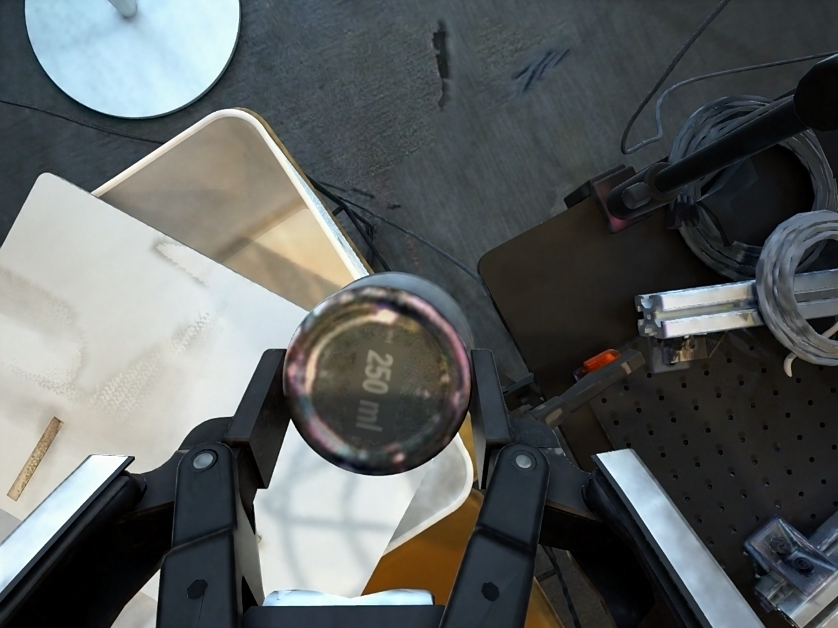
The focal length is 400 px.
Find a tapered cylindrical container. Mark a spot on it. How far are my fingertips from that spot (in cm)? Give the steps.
Where the fingertips would meet: at (383, 359), depth ≈ 13.6 cm
Tapered cylindrical container: at (391, 343), depth ≈ 11.4 cm
Forward = object depth - fingertip depth = 11.4 - 13.6 = -2.2 cm
Right of the fingertips ≈ 0.4 cm
Down from the fingertips ≈ -0.7 cm
Distance = √(forward² + right² + down²) = √((-2.2)² + 0.4² + (-0.7)²) = 2.3 cm
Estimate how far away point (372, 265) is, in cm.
113.1
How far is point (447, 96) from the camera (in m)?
1.124
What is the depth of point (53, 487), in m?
0.243
